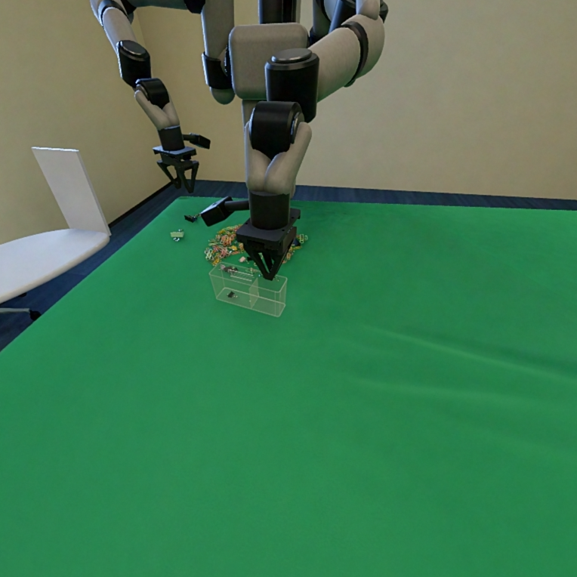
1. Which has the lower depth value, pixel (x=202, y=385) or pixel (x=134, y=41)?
Pixel (x=202, y=385) is in front.
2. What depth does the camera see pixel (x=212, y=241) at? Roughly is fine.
26 in or so.
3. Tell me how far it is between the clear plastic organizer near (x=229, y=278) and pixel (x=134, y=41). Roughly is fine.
I get 23 in.
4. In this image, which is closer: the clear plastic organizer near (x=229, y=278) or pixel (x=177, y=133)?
The clear plastic organizer near (x=229, y=278), by the look of it.
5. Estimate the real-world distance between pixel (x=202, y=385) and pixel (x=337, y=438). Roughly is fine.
About 8 in, straight-line.
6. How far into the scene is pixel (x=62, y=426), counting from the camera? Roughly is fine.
Depth: 11 in.
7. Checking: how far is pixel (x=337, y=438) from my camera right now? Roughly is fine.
Pixel (x=337, y=438) sits about 12 in away.
